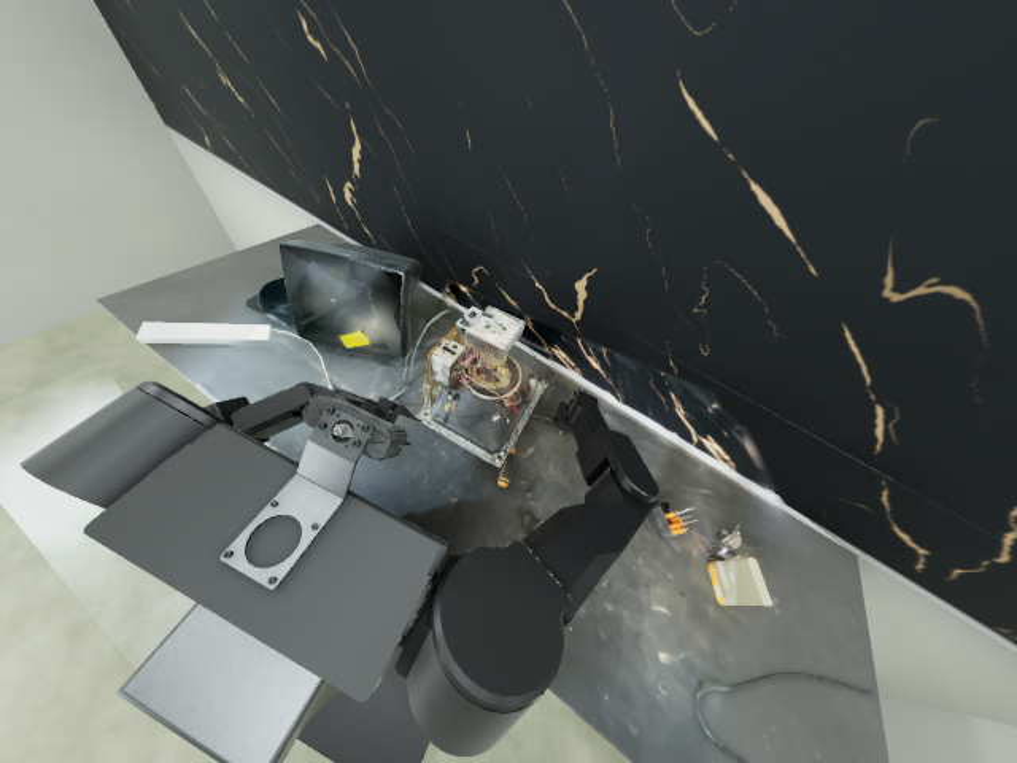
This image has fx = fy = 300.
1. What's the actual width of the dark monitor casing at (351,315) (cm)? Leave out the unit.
35.5
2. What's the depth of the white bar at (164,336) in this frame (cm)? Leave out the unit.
88.2
